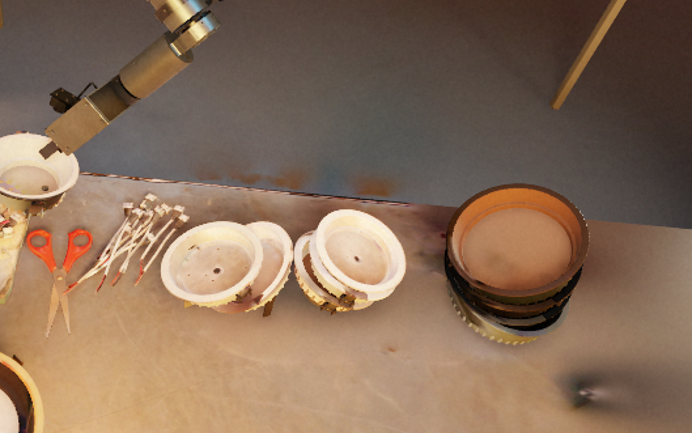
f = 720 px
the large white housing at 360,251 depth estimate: 1.09 m.
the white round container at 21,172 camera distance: 1.02 m.
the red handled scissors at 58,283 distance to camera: 1.00 m.
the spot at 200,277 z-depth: 1.03 m.
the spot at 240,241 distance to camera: 1.06 m.
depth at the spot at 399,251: 1.09 m.
